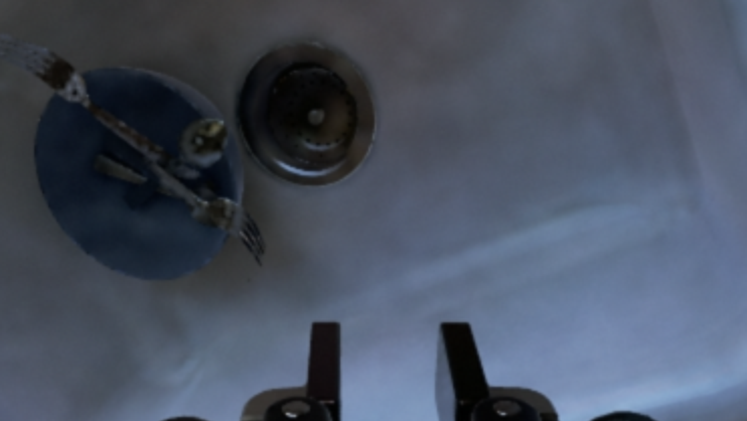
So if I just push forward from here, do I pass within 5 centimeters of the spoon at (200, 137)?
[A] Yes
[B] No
[B]
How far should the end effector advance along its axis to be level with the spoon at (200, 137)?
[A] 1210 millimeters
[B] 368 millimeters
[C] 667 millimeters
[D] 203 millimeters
[B]
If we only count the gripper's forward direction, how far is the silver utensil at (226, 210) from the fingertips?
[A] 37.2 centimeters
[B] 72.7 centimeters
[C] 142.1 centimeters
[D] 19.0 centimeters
[A]
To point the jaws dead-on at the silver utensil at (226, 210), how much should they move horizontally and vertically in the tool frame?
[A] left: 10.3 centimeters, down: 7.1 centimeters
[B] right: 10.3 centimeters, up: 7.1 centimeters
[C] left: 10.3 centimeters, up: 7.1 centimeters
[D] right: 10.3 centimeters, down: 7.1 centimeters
[A]
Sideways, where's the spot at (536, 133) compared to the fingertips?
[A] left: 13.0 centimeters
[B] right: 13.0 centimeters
[B]
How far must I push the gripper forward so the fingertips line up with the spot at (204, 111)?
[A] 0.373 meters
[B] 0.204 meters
[A]
